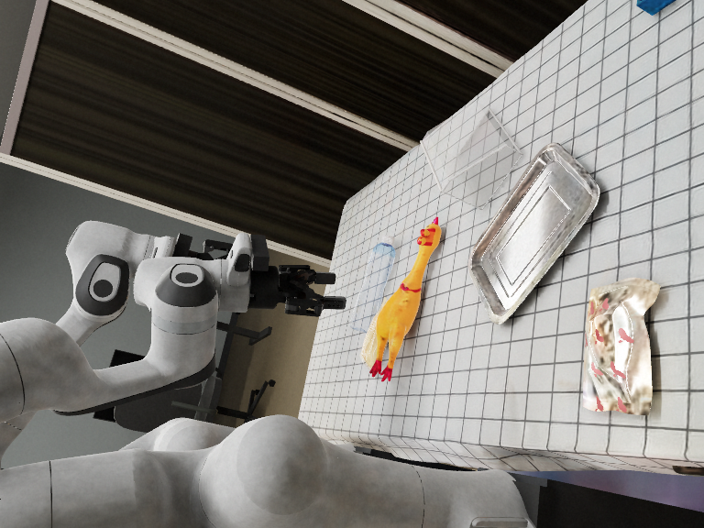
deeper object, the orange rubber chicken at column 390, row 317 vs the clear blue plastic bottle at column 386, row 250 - the clear blue plastic bottle
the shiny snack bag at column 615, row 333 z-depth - 64 cm
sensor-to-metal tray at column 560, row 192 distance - 83 cm
